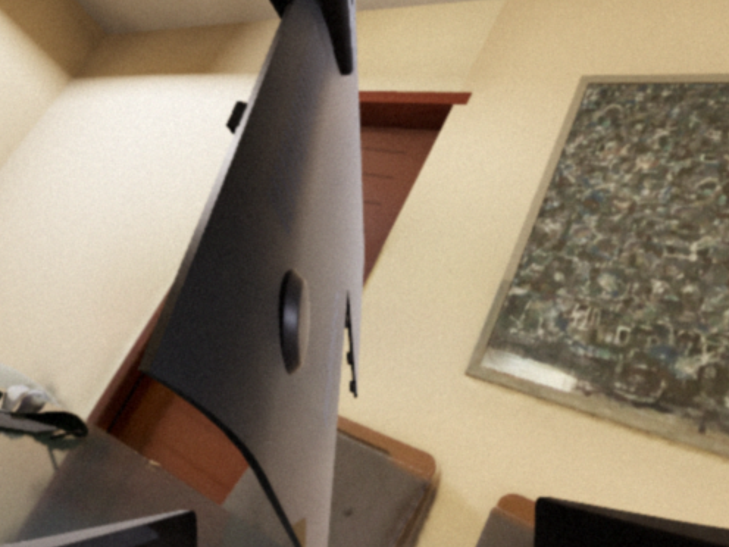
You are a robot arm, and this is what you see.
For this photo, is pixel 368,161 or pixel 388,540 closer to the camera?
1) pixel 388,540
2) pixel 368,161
1

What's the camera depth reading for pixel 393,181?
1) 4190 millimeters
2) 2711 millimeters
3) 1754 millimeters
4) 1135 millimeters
3

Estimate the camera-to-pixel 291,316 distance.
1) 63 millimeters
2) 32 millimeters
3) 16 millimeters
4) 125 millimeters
1

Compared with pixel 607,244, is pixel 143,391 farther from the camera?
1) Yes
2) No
1

